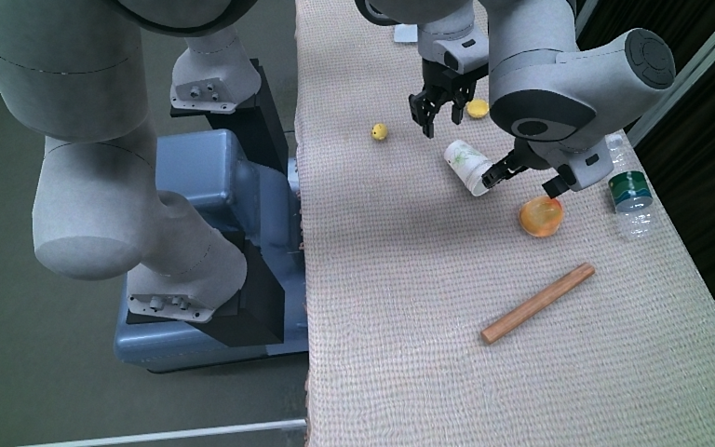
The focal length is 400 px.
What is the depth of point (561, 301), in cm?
70.4
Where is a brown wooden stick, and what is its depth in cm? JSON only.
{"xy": [507, 323], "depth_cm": 66.3}
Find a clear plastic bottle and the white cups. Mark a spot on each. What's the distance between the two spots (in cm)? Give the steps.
Clear plastic bottle: pixel (629, 191), depth ≈ 73.4 cm
White cups: pixel (463, 152), depth ≈ 79.2 cm
Difference in the image plane ≈ 30.5 cm
Depth difference = 79.2 - 73.4 = 5.8 cm
Straight-line distance = √(difference in the image plane² + depth difference²) = √(30.5² + 5.8²) = 31.0 cm
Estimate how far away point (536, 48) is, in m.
0.428
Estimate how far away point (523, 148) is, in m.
0.585
